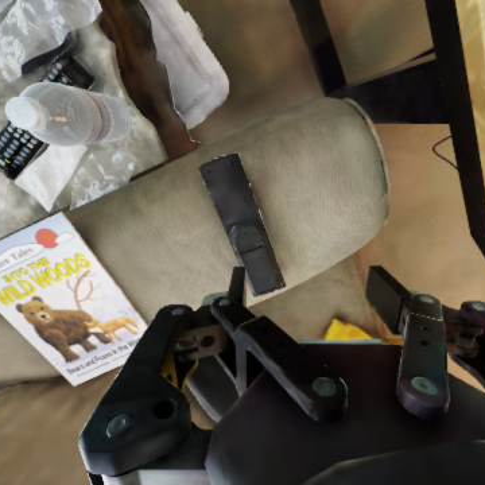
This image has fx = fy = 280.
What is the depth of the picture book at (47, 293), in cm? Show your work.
Real span ≈ 22.9 cm
Opposite edges: (5, 237), (107, 371)
Span in pixels = √((107 - 5)² + (371 - 237)²) = 168 px
Depth = focal length × real span / span in pixels = 280 × 22.9 / 168 = 38.2 cm
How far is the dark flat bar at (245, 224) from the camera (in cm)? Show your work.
Real span ≈ 4.7 cm
Opposite edges: (226, 232), (261, 218)
Span in pixels = √((261 - 226)² + (232 - 218)²) = 38 px
Depth = focal length × real span / span in pixels = 280 × 4.7 / 38 = 34.6 cm
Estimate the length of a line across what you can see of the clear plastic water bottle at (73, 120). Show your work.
Real span ≈ 6.6 cm
Opposite edges: (67, 146), (81, 89)
Span in pixels = √((81 - 67)² + (146 - 89)²) = 59 px
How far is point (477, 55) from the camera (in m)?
0.306
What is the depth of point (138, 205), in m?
0.363
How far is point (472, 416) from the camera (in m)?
0.069
